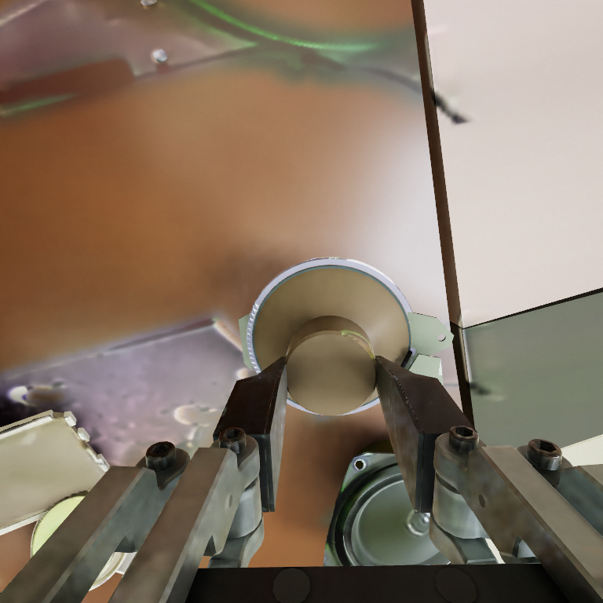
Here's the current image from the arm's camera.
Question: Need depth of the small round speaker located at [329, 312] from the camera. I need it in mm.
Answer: 137 mm, roughly.

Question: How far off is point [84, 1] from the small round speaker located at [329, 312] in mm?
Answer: 176 mm

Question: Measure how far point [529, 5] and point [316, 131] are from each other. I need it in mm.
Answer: I get 121 mm.

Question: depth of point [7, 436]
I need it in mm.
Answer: Roughly 169 mm.

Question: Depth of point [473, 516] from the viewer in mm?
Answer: Depth: 68 mm.

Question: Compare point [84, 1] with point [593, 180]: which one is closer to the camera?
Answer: Point [84, 1].

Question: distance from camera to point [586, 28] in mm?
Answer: Maybe 184 mm.

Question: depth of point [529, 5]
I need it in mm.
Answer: That's 179 mm.

